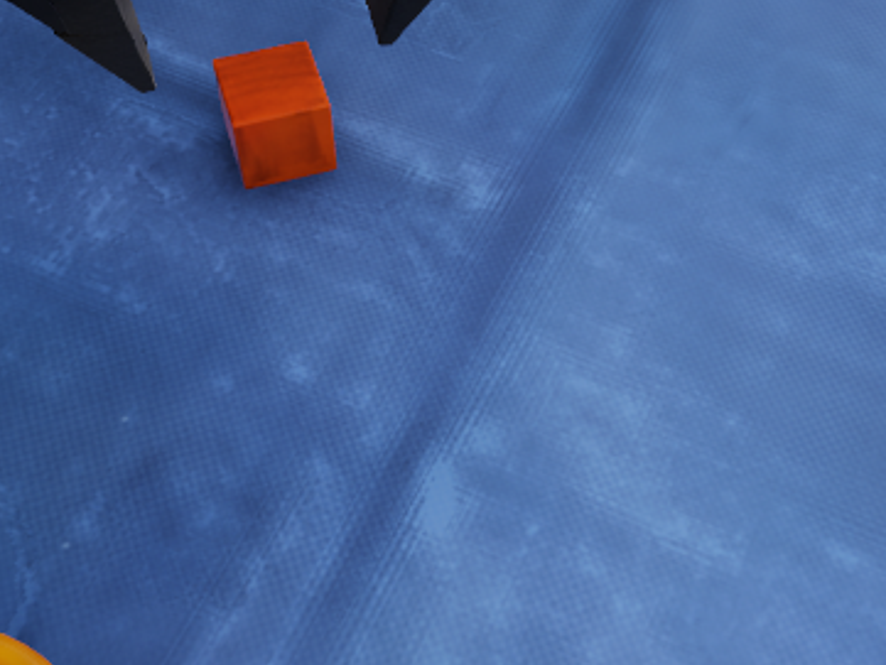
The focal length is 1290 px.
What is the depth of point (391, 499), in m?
0.297
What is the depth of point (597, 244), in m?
0.339
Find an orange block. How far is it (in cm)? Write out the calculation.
Location: (273, 104)
Edges: (262, 49), (292, 178)
Apparent size = sqrt((292 - 262)^2 + (178 - 49)^2) = 132 px
Real size: about 3.4 cm
Distance = focal length * real size / apparent size = 1290 * 3.4 / 132 = 33.2 cm
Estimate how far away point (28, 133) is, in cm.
34.9
